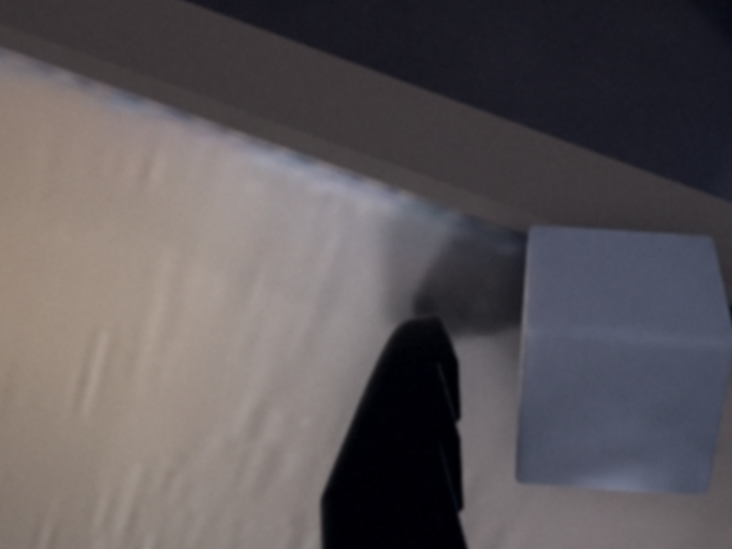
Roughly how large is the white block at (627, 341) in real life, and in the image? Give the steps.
Real span ≈ 2.6 cm
Opposite edges: (618, 489), (634, 232)
Span in the image = sqrt((634 - 618)^2 + (489 - 232)^2) = 257 px
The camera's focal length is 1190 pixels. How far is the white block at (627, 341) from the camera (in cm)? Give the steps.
Distance from the camera = focal length * real span / span in the image = 1190 * 2.6 / 257 = 12.0 cm
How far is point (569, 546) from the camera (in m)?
0.15
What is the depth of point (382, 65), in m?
0.94
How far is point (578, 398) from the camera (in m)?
0.11
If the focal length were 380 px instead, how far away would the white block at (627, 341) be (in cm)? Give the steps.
Distance from the camera = focal length * real span / span in the image = 380 * 2.6 / 257 = 3.8 cm
